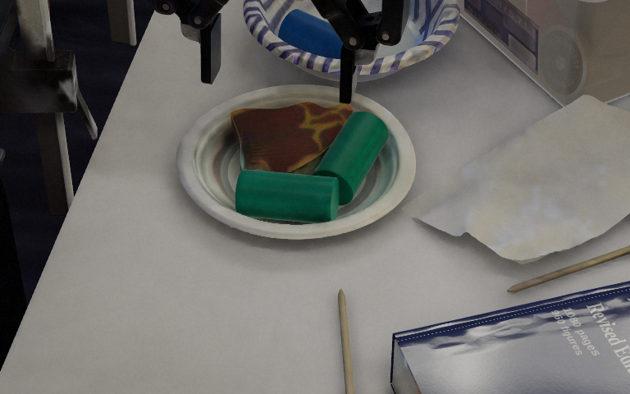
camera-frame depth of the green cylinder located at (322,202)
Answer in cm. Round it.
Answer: 88cm
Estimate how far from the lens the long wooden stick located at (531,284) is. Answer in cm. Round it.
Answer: 87cm
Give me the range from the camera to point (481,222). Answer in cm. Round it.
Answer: 89cm
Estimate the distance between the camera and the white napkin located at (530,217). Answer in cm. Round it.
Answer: 90cm
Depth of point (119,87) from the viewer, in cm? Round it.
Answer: 223cm
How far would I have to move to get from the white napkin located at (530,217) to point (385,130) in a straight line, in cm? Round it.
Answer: 11cm
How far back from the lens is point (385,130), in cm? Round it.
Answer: 94cm
